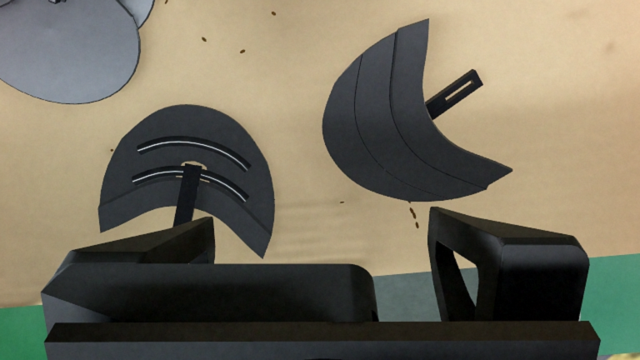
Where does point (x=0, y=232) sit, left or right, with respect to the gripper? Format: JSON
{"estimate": "left"}
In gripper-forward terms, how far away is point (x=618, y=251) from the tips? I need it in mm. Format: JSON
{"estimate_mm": 62}
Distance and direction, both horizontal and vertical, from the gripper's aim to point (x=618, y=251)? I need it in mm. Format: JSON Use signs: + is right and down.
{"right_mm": 136, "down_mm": 45}
